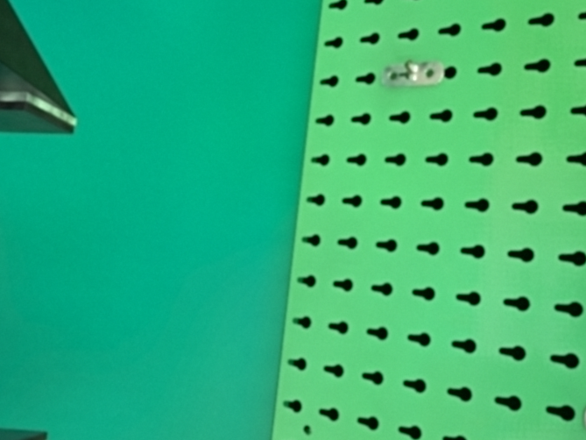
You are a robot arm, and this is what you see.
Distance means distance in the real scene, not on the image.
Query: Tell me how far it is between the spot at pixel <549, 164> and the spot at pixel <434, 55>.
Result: 18.6 centimeters
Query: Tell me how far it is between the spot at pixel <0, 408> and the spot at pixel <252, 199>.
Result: 32.7 centimeters
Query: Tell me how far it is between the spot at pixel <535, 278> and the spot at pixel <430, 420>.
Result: 18.7 centimeters
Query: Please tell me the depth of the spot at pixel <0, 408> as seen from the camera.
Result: 42.8 centimeters
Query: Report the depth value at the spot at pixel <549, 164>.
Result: 59.5 centimeters
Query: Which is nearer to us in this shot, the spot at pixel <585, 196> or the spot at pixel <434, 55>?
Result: The spot at pixel <585, 196>
